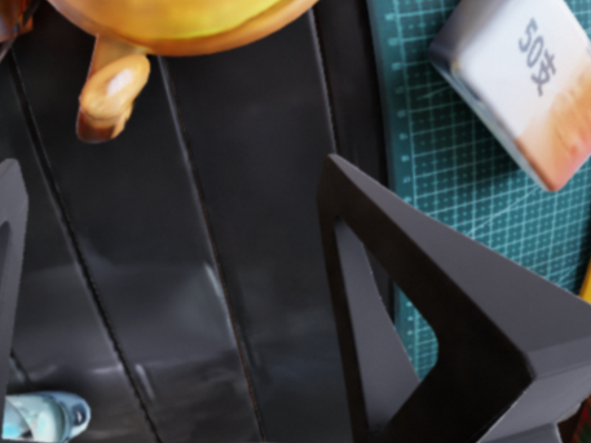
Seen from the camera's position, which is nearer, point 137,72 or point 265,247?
point 137,72

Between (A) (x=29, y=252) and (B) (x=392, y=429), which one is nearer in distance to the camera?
(B) (x=392, y=429)

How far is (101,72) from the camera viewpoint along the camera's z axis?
0.373ft

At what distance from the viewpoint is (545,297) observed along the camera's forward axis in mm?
65

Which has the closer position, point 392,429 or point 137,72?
point 392,429

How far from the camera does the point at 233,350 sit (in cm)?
24.6

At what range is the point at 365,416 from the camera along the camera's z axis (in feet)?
0.332

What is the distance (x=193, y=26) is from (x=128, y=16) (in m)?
0.015

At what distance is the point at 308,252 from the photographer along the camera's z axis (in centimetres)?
22.6

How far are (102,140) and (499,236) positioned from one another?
18.7 cm

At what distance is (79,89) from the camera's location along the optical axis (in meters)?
0.176

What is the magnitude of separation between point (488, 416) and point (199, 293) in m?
0.180

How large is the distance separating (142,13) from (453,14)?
0.125m

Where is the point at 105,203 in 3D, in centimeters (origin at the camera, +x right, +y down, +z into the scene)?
(-7.7, -0.7, 19.9)

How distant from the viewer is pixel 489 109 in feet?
0.573

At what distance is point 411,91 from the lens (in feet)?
0.642

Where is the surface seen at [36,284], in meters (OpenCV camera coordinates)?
(-0.116, 0.032, 0.213)
